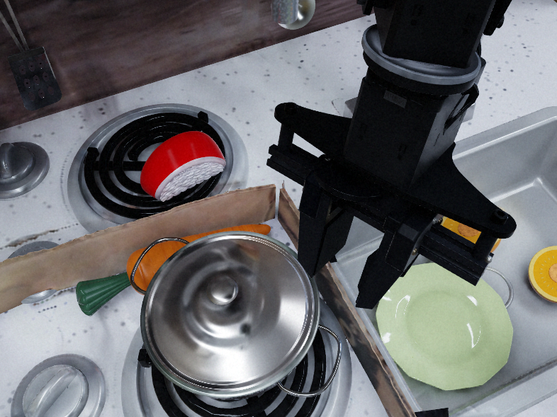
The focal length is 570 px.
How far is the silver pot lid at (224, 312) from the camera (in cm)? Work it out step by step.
True span ≈ 8.7 cm
Endpoints: (145, 312), (313, 312)
Apparent span = 313 - 145 = 168 px
Depth = focal length * true span / apparent span = 570 * 8.7 / 168 = 29.5 cm
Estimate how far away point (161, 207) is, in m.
0.375
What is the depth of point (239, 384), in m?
0.271
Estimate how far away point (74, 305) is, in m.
0.353
